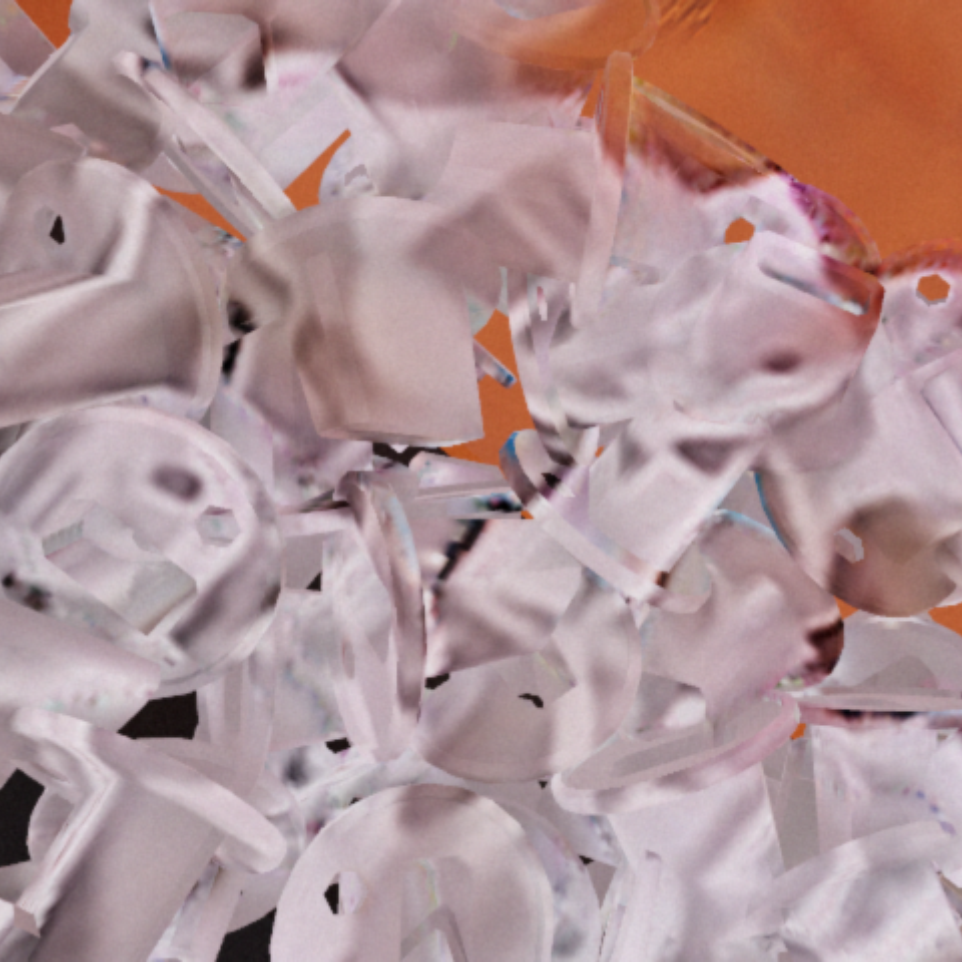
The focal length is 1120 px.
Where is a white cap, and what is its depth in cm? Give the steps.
Position in the image: (57, 574)
Opposite edges: (5, 453), (272, 623)
Size in pixels = √((272 − 5)² + (623 − 453)²) = 317 px
Real size ≈ 3.3 cm
Distance = focal length × real size / size in pixels = 1120 × 3.3 / 317 = 11.7 cm
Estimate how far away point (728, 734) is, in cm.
14.8
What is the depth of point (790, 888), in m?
0.14
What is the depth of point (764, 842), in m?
0.14
